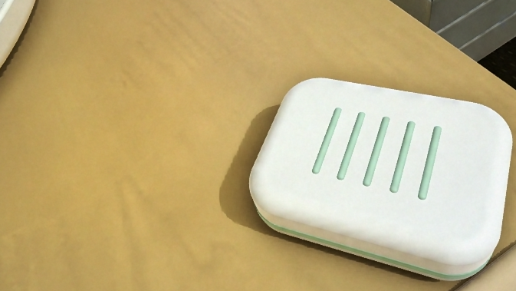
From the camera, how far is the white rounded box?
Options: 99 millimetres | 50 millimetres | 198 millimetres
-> 99 millimetres
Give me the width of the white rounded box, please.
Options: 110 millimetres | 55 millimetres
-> 55 millimetres
